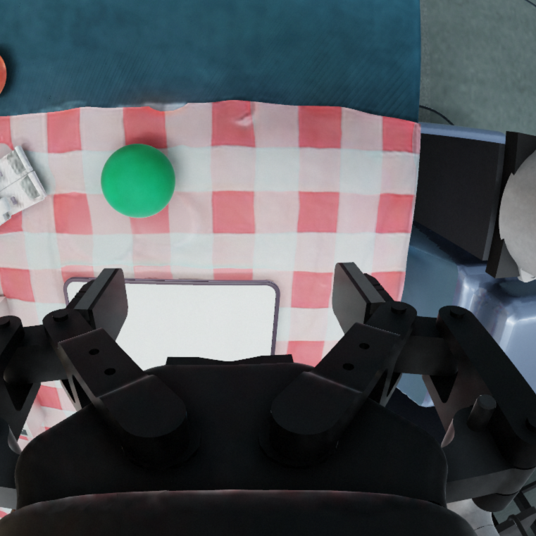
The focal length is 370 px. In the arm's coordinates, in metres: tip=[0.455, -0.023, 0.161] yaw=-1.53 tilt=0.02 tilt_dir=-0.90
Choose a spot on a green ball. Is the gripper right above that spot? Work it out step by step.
Green ball: pixel (145, 167)
Spot straight below the gripper: (224, 192)
Error right in the picture ≈ -0.061 m
Error up in the picture ≈ 0.032 m
Picture right, in the arm's axes = (cos(yaw), sin(yaw)) = (cos(-1.53), sin(-1.53)) = (0.041, -0.999)
Picture up, in the arm's axes = (-sin(yaw), cos(yaw)) = (0.999, 0.041)
Move = error right × picture right + error up × picture up = -0.061 × (0.041, -0.999) + 0.032 × (0.999, 0.041) = (0.029, 0.062) m
New position = tip + move = (0.455, -0.023) + (0.029, 0.062) = (0.484, 0.039) m
Length of the move = √(0.029² + 0.062²) = 0.068 m
Lined up (within 0.02 m)? 0.068 ≥ 0.02, so no
